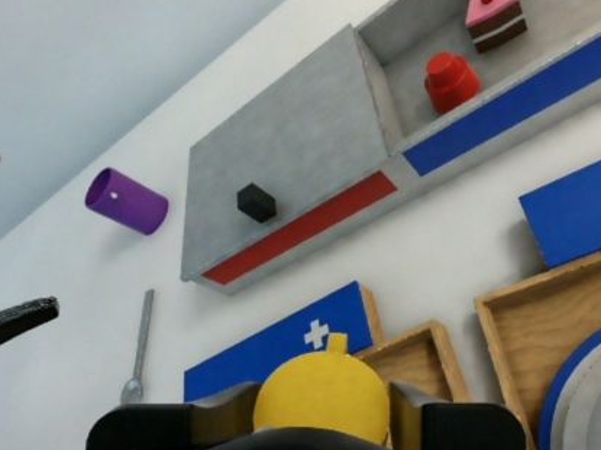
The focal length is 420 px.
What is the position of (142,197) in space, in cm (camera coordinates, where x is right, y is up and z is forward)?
(-16.5, 2.6, 48.0)

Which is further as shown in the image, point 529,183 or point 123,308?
point 123,308

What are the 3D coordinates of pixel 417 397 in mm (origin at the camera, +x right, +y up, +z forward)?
(37, -54, 124)

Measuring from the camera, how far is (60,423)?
44.8cm

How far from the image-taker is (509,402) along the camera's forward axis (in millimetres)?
170

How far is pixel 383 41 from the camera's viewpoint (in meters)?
0.332

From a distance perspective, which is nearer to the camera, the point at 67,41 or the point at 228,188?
the point at 228,188

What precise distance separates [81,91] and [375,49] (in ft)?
1.547

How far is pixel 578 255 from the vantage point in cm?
17.6

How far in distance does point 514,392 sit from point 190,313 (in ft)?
0.938

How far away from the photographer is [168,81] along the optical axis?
0.632m

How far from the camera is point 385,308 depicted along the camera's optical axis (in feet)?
0.831

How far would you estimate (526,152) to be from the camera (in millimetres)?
239

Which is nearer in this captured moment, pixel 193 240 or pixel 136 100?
pixel 193 240

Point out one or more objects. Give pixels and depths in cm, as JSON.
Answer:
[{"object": "beaker", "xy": [109, 191], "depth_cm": 45.7}, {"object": "spoon", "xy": [132, 392], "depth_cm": 38.3}, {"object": "cake", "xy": [497, 3], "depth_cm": 26.1}, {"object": "small red stepped cylinder", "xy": [442, 88], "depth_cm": 27.1}]

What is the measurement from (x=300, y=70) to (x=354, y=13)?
0.428ft

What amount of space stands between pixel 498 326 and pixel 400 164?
0.108 meters

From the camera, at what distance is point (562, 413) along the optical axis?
15.6 centimetres
